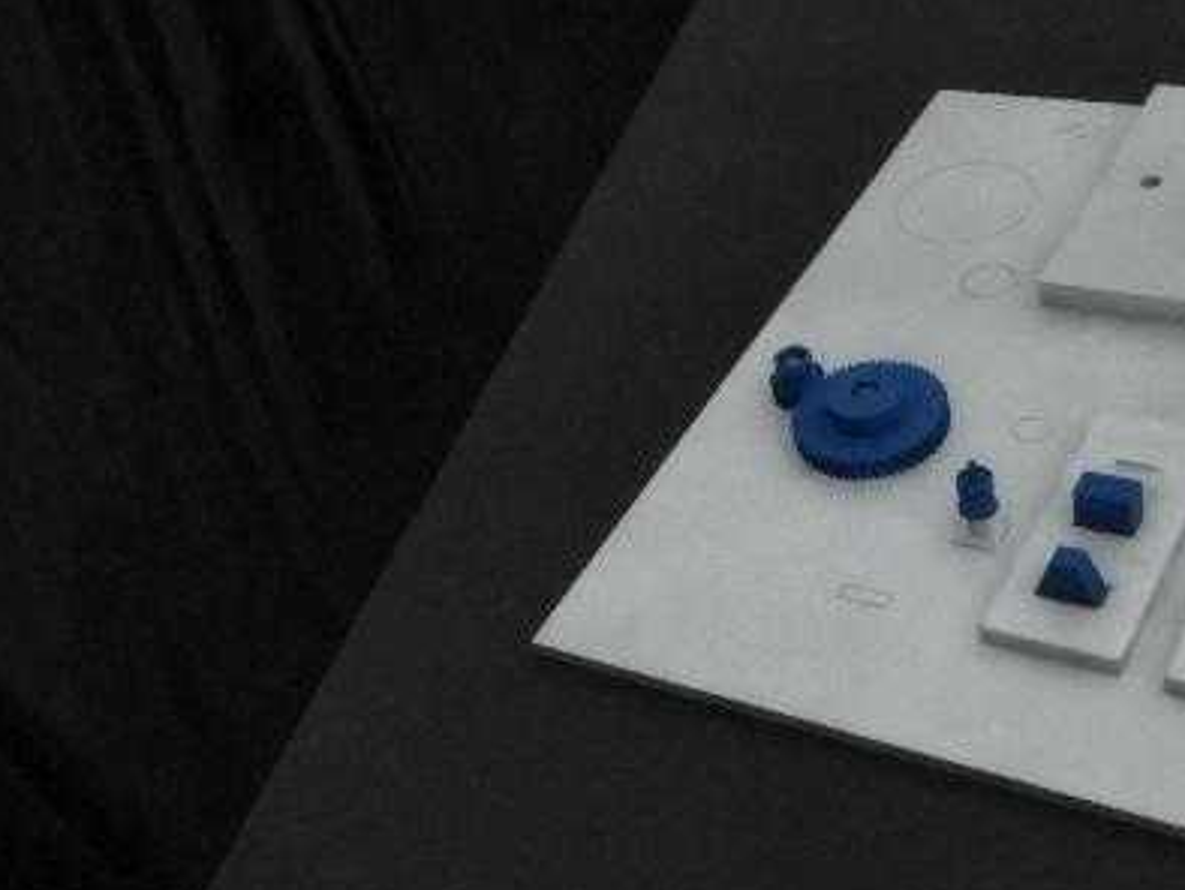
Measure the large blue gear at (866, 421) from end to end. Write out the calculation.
True span ≈ 6.2 cm
Opposite edges: (794, 436), (949, 405)
Span in pixels = sqrt((949 - 794)^2 + (436 - 405)^2) = 158 px
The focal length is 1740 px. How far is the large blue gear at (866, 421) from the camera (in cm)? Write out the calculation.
Depth = focal length * true span / span in pixels = 1740 * 6.2 / 158 = 68.3 cm
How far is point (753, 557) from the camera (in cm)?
65.8
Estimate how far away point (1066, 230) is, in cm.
76.1
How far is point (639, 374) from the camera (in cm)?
76.9
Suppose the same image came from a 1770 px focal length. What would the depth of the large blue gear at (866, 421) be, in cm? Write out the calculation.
Depth = focal length * true span / span in pixels = 1770 * 6.2 / 158 = 69.5 cm
